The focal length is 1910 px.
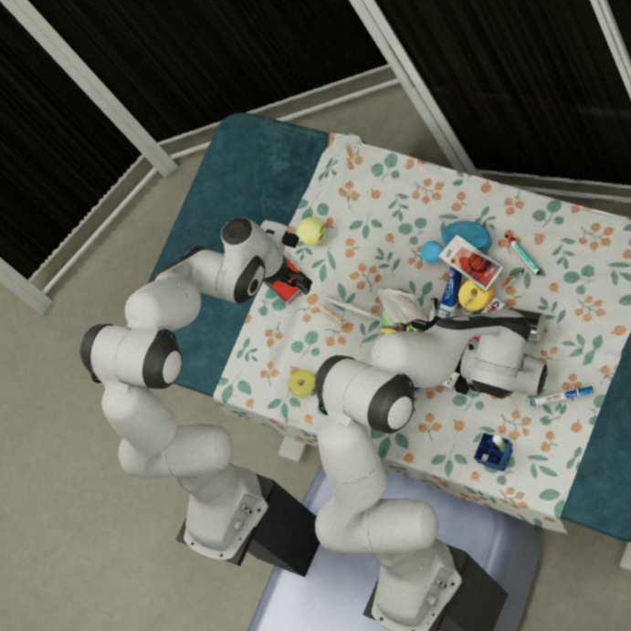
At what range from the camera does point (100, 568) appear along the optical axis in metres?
5.30

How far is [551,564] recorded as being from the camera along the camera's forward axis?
486.4 cm

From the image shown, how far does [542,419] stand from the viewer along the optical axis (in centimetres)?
423.1

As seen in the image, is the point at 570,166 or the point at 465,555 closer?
the point at 465,555

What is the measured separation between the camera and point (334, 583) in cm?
467.2

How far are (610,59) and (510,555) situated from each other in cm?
119.9

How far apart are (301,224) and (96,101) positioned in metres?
1.01

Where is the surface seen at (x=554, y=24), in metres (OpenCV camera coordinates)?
(0.538, -0.655, 4.293)

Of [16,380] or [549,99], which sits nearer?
[549,99]

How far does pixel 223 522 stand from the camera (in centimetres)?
429.9

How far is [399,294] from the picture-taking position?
4.45 metres

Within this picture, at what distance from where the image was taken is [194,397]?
5.40m

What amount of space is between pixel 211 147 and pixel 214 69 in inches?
21.88

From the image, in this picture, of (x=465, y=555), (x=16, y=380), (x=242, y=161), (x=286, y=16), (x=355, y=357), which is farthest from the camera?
(x=16, y=380)

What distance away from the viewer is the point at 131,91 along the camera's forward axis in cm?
532.8

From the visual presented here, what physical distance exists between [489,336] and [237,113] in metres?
1.17

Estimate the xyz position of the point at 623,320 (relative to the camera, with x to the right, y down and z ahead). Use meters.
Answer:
(0.686, 0.010, 4.255)
